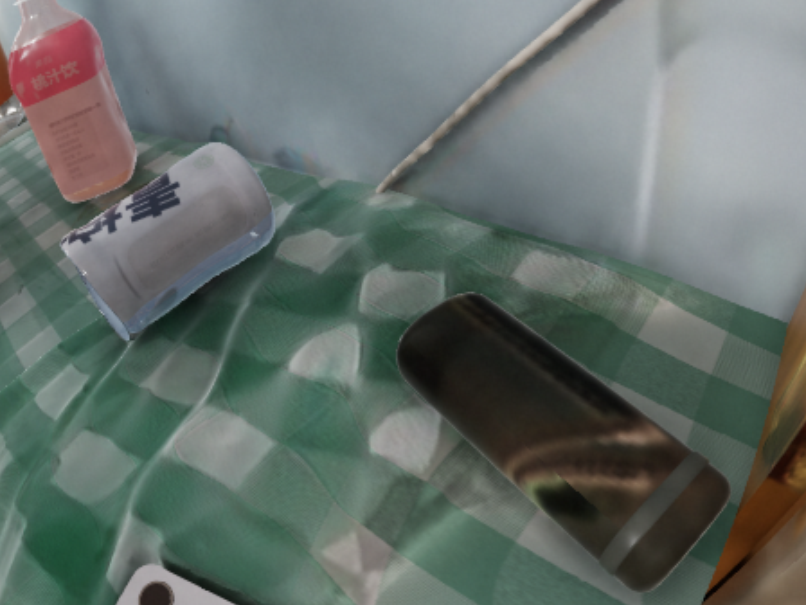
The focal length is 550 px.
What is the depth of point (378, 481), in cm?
20.5
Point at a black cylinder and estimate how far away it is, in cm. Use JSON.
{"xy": [646, 497], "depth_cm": 15.4}
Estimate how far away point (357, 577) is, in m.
0.18
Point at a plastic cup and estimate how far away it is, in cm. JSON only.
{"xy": [202, 216], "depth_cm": 27.0}
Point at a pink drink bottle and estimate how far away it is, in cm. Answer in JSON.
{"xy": [83, 170], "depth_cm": 40.1}
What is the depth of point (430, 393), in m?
0.21
